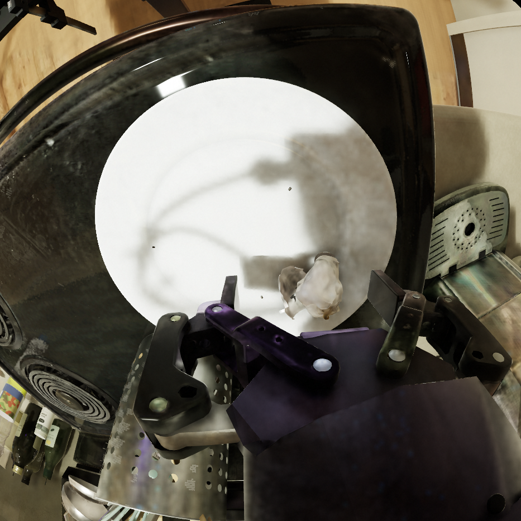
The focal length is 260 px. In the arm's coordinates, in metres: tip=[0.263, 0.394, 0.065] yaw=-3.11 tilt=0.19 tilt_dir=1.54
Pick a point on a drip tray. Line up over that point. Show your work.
Drip tray: at (462, 223)
Spot straight below the gripper: (296, 255)
Error right in the picture ≈ 0.200 m
Error up in the picture ≈ 0.017 m
Picture right, in the arm's axes = (cos(yaw), sin(yaw)) = (cos(-3.11), sin(-3.11)) = (-1.000, -0.032)
Picture up, in the arm's axes = (-sin(yaw), cos(yaw)) = (0.032, -1.000)
Move = error right × picture right + error up × picture up = 0.200 × (-1.000, -0.032) + 0.017 × (0.032, -1.000) = (-0.199, -0.023) m
New position = tip + move = (0.263, 0.394) + (-0.199, -0.023) = (0.064, 0.371) m
Length of the move = √((-0.199)² + (-0.023)²) = 0.200 m
Lined up before moving (within 0.02 m)? 0.200 ≥ 0.02, so no
